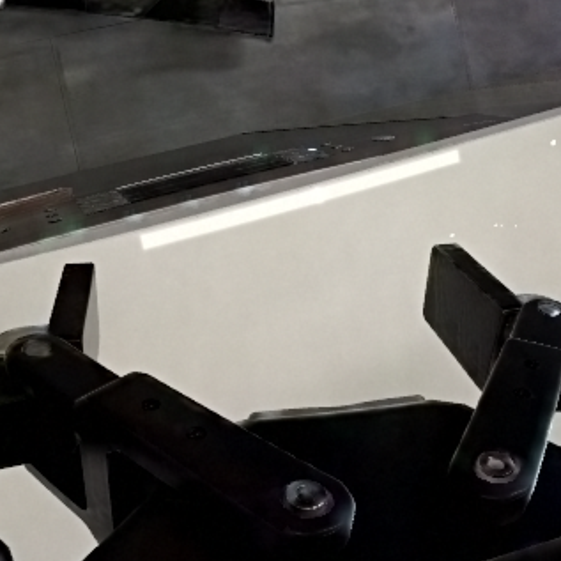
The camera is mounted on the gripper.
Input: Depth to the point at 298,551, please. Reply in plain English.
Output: Looking through the camera, the point at 298,551 is about 71 mm away.
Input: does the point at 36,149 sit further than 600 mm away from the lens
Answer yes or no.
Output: yes
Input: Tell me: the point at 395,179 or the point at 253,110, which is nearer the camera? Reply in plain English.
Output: Of the point at 395,179 and the point at 253,110, the lower depth value goes to the point at 395,179.
